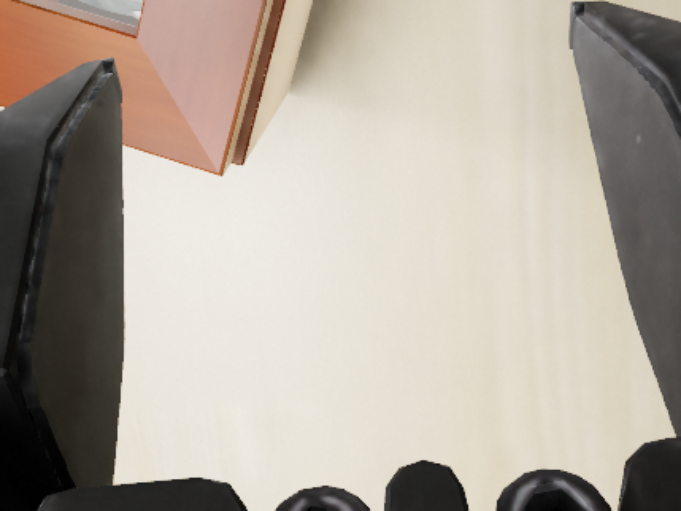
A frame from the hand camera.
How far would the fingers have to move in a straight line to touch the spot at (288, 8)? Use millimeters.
roughly 86 millimeters
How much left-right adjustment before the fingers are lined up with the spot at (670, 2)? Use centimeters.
8.2 centimeters right, roughly.
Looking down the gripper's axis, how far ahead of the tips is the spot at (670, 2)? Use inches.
3.7 inches ahead.
